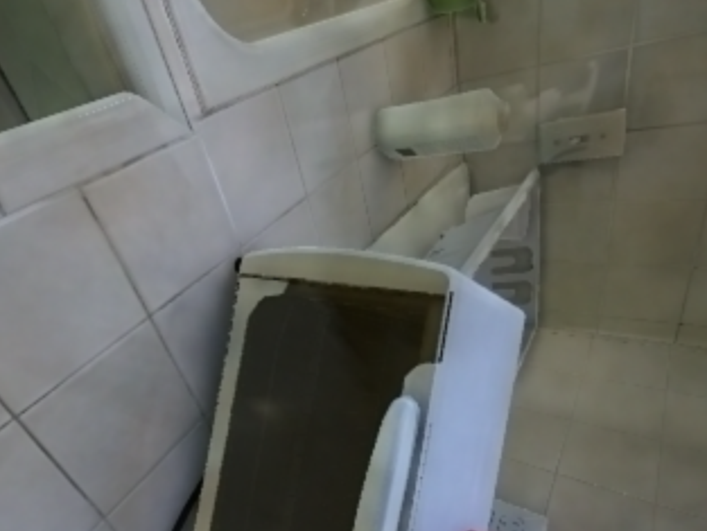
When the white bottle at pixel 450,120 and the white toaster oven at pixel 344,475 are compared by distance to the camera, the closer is the white toaster oven.
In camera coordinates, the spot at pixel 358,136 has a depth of 55.2 centimetres.
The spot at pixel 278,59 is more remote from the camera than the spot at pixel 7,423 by 20.5 centimetres.
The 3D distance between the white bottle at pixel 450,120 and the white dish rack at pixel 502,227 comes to 18.3 centimetres.
